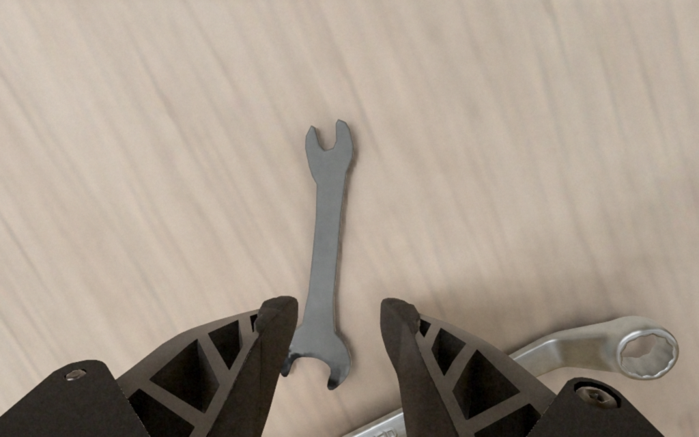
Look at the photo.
Input: Estimate the camera's range to the grey open end wrench at (310,332). I need it in centimetres.
Output: 16.8 centimeters
Input: Say which is nearer to the lens: the spot at pixel (181,248) or the spot at pixel (458,347).
Output: the spot at pixel (458,347)
Input: What's the straight distance from the grey open end wrench at (310,332) over to the silver ring wrench at (583,343), in centimetres?
Output: 11.1 centimeters
Input: How far is the spot at pixel (669,340) from where the picture was taken, in centimetres?
Output: 14.2 centimeters
